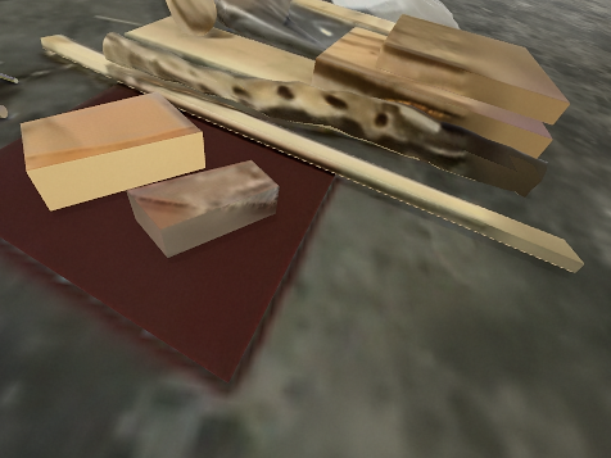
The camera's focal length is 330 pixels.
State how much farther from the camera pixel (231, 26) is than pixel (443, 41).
The gap is 55 mm.
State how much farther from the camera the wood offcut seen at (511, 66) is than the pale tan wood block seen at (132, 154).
The gap is 59 mm.
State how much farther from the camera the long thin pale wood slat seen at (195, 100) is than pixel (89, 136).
The gap is 45 mm.
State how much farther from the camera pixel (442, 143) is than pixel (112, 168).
The gap is 46 mm.
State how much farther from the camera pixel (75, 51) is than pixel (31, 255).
The gap is 68 mm.
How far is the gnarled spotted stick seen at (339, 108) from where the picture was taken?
Roughly 149 mm.
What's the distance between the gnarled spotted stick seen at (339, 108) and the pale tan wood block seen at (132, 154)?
It comes to 90 mm.
